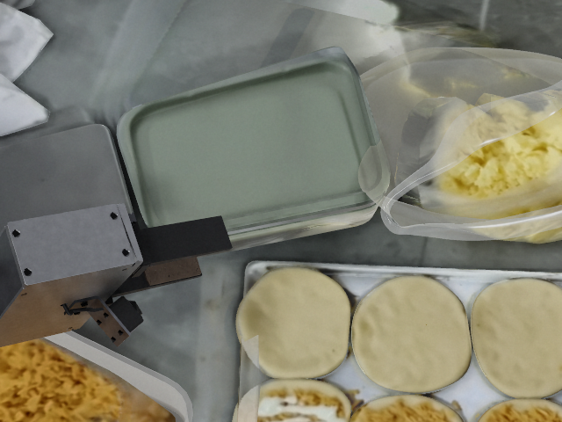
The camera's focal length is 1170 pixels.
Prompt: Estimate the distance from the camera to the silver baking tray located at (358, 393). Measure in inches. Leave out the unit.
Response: 39.3

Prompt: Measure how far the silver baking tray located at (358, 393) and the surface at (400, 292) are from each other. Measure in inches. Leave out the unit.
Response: 3.8

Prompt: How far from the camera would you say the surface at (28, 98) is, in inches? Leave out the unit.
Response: 43.1

